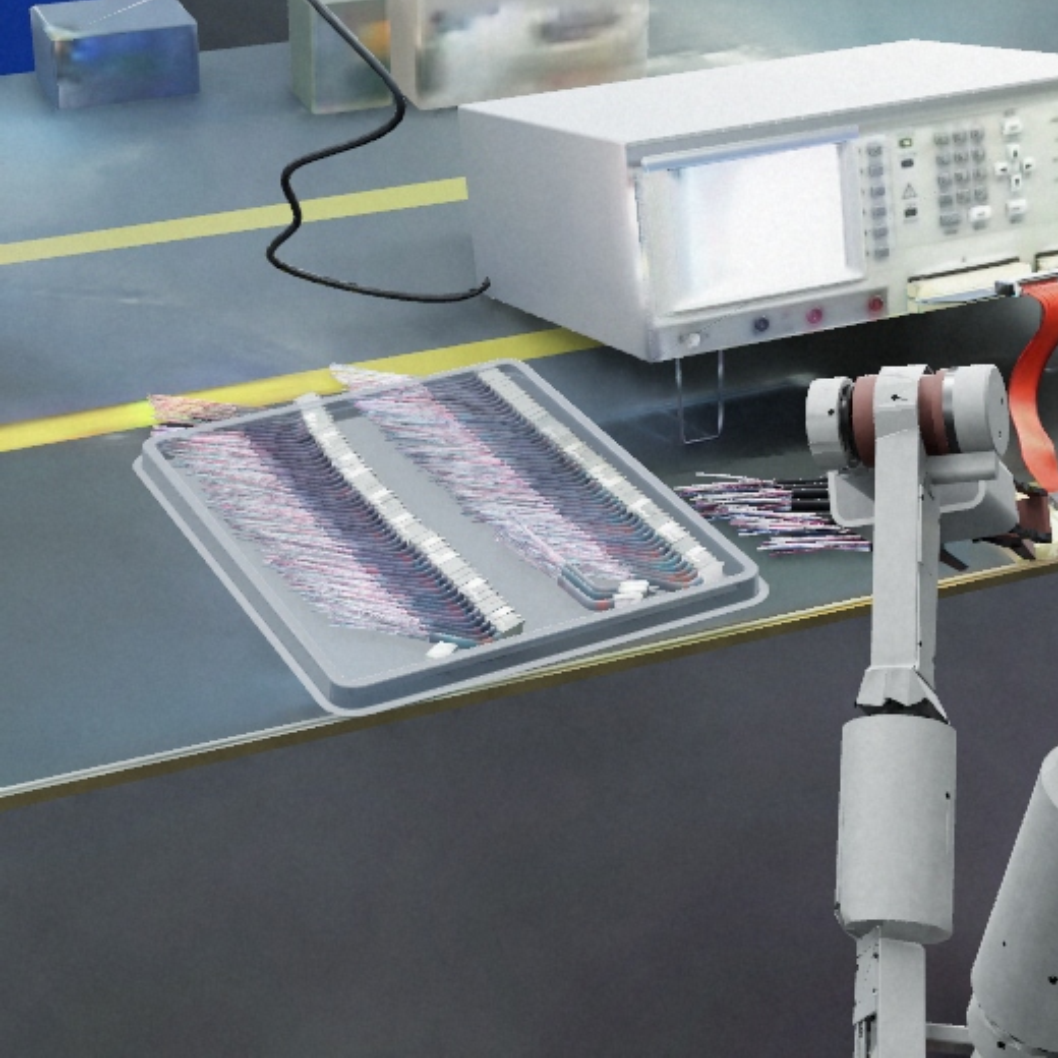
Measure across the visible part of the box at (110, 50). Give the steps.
Real size ~ 16.0 cm
Opposite edges: (34, 59), (197, 41)
Apparent size = sqrt((197 - 34)**2 + (59 - 41)**2) = 164 px
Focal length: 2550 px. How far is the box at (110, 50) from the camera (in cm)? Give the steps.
Distance from the camera = focal length * real size / apparent size = 2550 * 16.0 / 164 = 248.8 cm
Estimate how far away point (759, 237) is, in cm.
176.9
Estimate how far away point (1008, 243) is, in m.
1.851
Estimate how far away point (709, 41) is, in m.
2.634
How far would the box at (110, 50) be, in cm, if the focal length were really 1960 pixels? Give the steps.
Distance from the camera = focal length * real size / apparent size = 1960 * 16.0 / 164 = 191.2 cm
